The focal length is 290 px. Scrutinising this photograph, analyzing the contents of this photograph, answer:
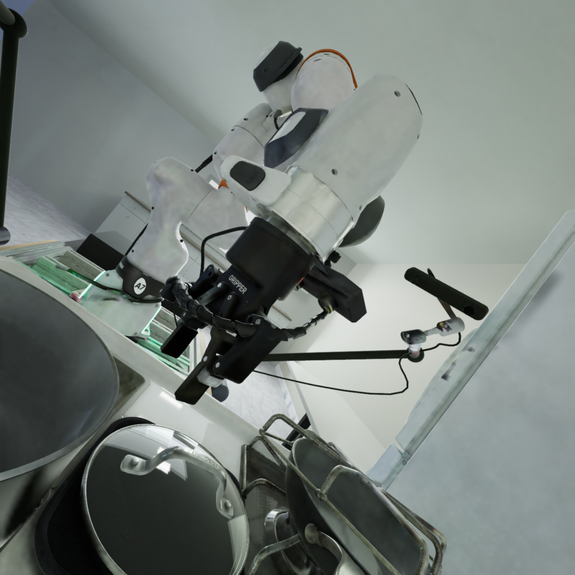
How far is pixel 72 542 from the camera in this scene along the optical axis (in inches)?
7.50

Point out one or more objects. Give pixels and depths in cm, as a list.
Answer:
- grate (258, 437): 44.4 cm
- pot lid (129, 526): 20.8 cm

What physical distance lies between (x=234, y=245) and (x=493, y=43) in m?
1.533

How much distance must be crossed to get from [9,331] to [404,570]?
0.480 meters

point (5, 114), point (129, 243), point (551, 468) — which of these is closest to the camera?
point (551, 468)

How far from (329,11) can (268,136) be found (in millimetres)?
1366

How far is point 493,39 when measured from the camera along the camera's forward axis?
1.117m

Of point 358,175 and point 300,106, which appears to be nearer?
point 358,175

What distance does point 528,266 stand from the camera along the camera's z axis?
25.51 inches

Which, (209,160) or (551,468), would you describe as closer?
(551,468)

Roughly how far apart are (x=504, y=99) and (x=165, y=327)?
66.66 inches

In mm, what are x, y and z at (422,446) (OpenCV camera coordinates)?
(269, 318, 571)

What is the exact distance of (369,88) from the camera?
25.5 centimetres

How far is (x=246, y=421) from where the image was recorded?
49.9cm

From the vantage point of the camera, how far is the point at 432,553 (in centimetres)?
43.8

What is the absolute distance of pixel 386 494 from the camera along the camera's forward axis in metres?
0.349

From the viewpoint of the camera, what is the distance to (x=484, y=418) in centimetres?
50.6

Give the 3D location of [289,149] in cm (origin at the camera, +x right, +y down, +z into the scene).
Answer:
(0.2, -14.1, 29.3)
